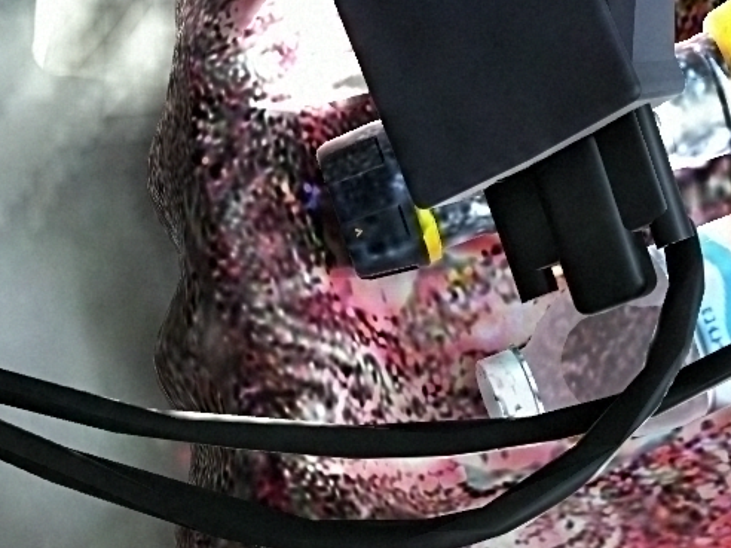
Prompt: From the camera, how far is pixel (397, 487)?
a: 857 mm
b: 542 mm
Response: a

Prompt: From the camera, how far is pixel (722, 415)?
a: 1701 mm
b: 3415 mm
c: 422 mm
d: 847 mm
Response: d

Prompt: From the camera, how far is pixel (614, 245)?
a: 558 mm
b: 321 mm
Response: b

Prompt: From the camera, how far is pixel (242, 171)?
a: 881 mm
b: 4197 mm
c: 1923 mm
Response: a

